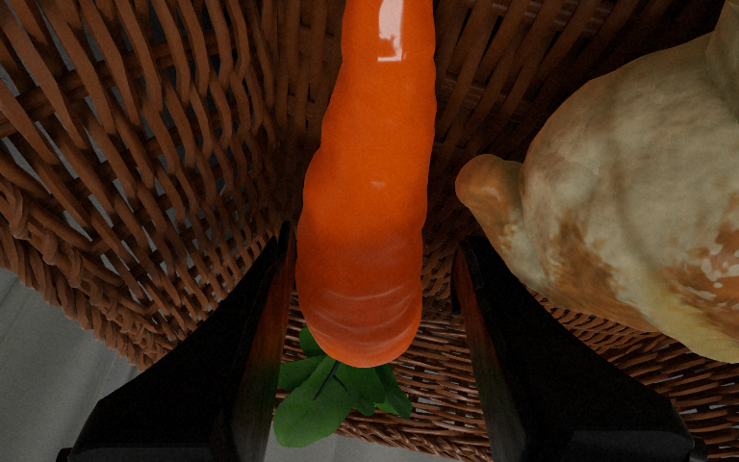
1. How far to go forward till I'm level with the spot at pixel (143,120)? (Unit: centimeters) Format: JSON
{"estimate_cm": 3.9}
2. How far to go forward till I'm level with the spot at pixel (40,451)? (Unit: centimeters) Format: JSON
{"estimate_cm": 5.3}
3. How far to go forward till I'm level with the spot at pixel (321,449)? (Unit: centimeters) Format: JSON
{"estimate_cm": 7.5}
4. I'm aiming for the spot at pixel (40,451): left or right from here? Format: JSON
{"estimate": "left"}
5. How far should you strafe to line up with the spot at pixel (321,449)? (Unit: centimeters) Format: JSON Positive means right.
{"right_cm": -4.1}
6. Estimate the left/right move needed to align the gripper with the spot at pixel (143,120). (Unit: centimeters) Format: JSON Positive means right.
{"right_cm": -7.8}
